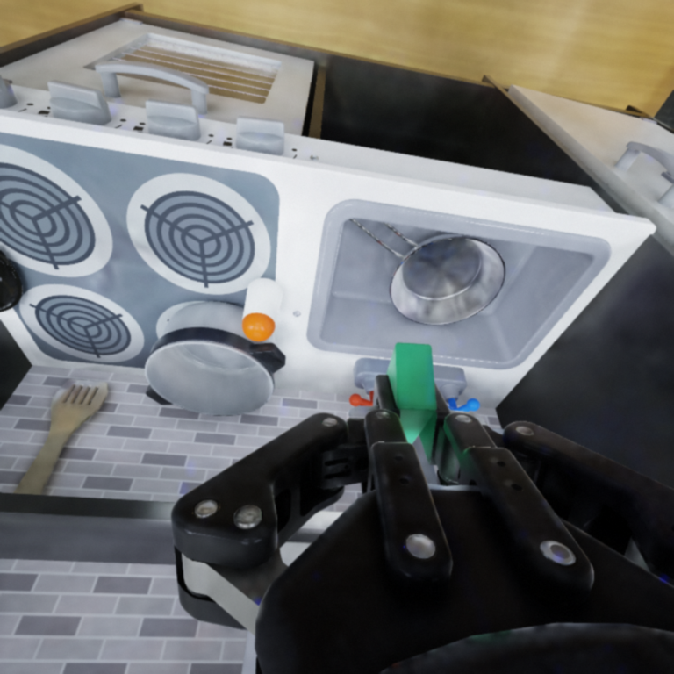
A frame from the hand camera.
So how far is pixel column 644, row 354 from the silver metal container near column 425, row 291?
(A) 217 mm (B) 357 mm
(A) 217 mm
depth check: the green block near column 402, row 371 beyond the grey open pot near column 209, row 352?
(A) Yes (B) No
(B) No
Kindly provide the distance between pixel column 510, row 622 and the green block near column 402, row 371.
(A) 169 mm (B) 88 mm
(B) 88 mm
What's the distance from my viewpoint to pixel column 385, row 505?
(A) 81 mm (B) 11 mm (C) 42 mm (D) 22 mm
(A) 81 mm
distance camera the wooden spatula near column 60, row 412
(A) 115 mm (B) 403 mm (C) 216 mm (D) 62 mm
(B) 403 mm
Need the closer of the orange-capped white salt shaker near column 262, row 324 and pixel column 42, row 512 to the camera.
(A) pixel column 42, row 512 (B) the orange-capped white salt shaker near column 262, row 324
(A) pixel column 42, row 512
